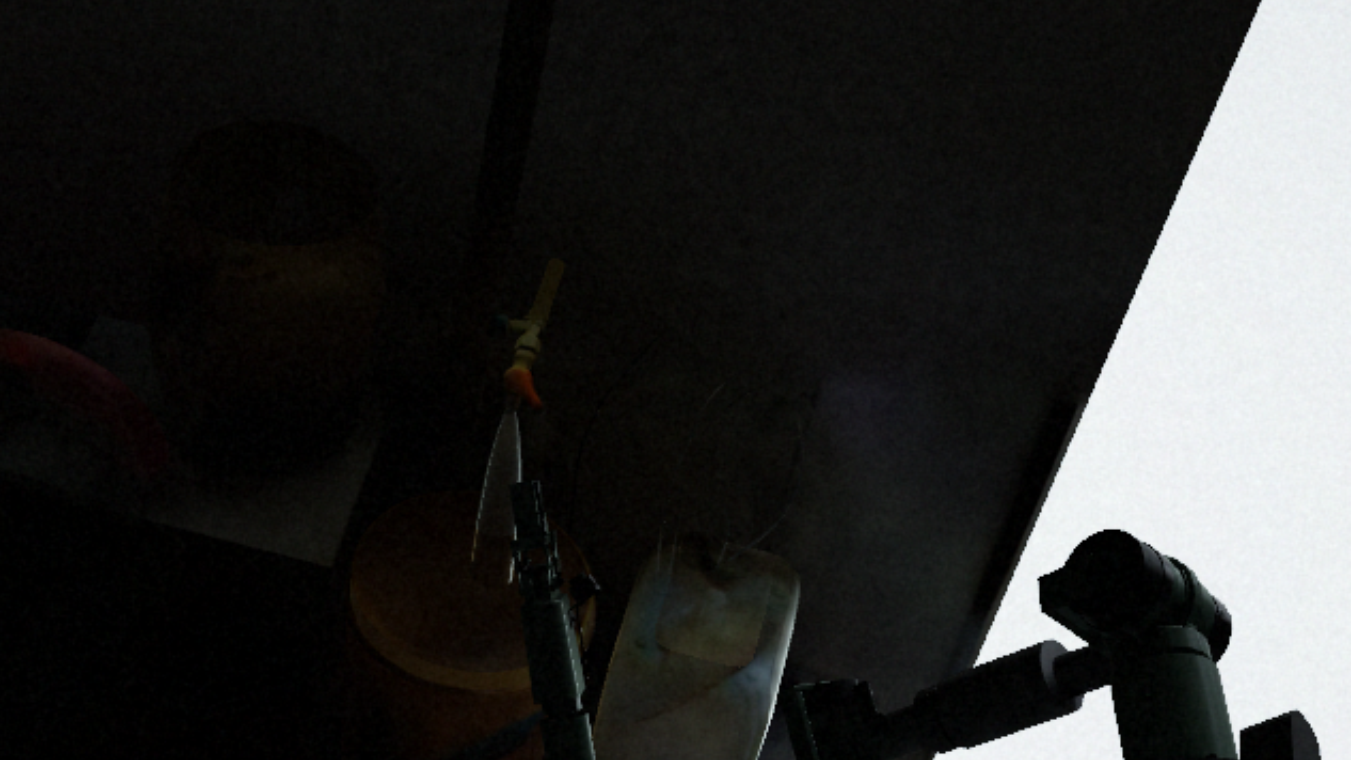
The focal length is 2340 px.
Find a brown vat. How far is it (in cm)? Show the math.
Position in the image: (225, 291)
Opposite edges: (255, 469), (277, 119)
Size in the image = sqrt((277 - 255)**2 + (469 - 119)**2) = 351 px
Real size ~ 39.7 cm
Distance from the camera = focal length * real size / size in the image = 2340 * 39.7 / 351 = 264.7 cm
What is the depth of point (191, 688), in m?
2.84
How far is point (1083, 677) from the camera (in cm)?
217.6
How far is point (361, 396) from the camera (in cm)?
271.3
